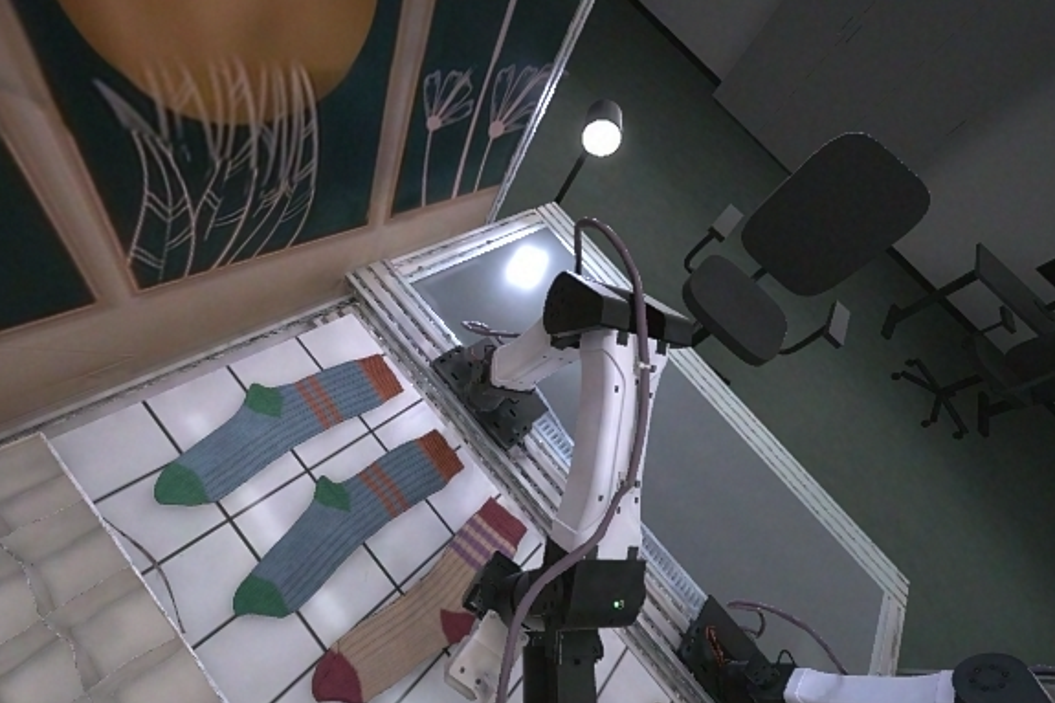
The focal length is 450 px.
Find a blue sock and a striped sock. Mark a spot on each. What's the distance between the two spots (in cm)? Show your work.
Blue sock: at (320, 553), depth ≈ 56.4 cm
Striped sock: at (410, 645), depth ≈ 55.3 cm
Offset across the image ≈ 16.0 cm
Depth offset = 56.4 − 55.3 = 1.1 cm
Total distance = √(offset across the image² + depth offset²) = √(16.0² + 1.1²) = 16.0 cm
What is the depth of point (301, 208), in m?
0.602
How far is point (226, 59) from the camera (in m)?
0.403
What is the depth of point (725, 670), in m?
0.692
